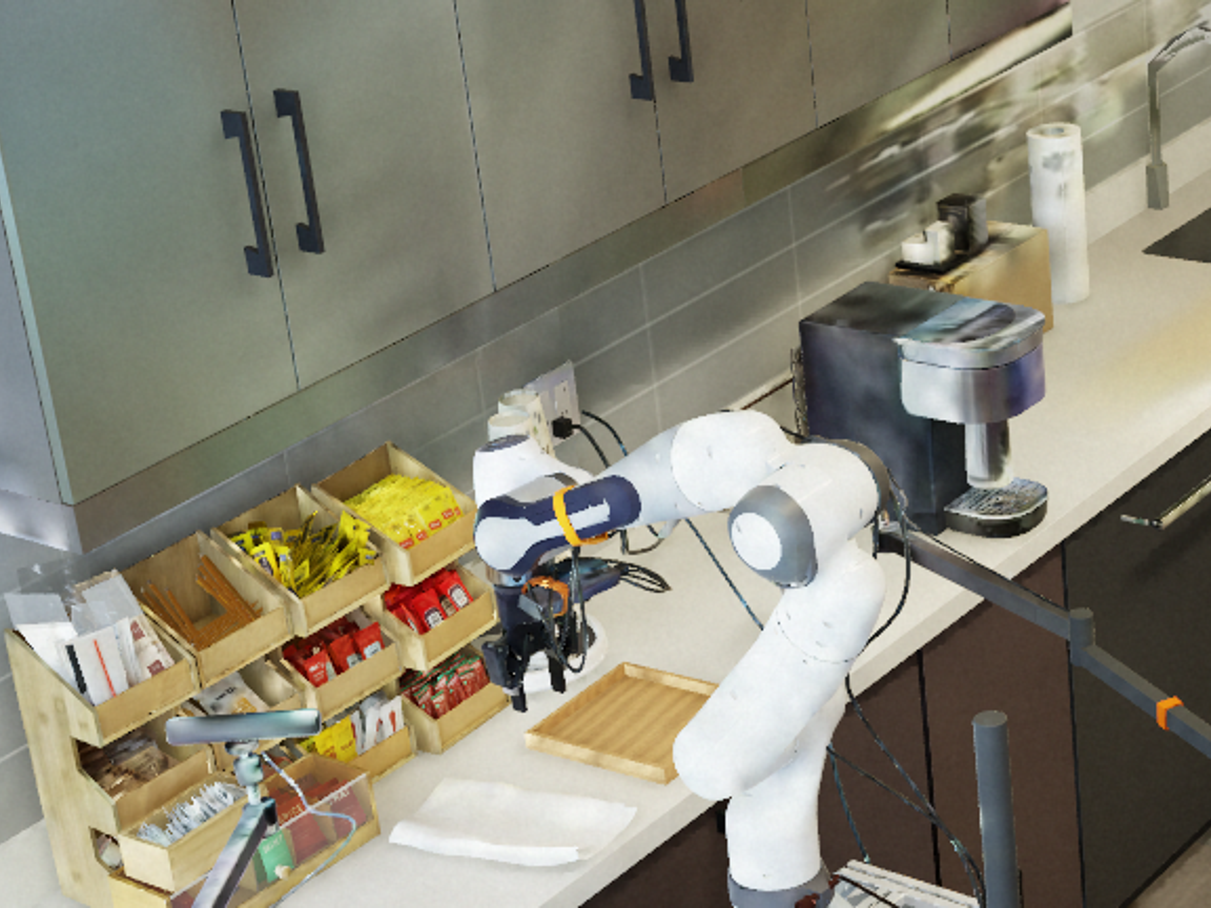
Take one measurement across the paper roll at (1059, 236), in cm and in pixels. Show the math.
True span ≈ 33.3 cm
Endpoints: (1053, 124), (1064, 304)
Apparent span = sqrt((1064 - 1053)^2 + (304 - 124)^2) = 180 px
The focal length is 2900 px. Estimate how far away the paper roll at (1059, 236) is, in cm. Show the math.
Distance from the camera = focal length * true span / apparent span = 2900 * 33.3 / 180 = 536.5 cm
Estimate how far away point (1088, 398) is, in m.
4.942
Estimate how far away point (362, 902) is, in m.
3.685
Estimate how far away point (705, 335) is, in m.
4.734
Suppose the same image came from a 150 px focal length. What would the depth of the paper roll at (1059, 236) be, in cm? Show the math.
Distance from the camera = focal length * true span / apparent span = 150 * 33.3 / 180 = 27.8 cm
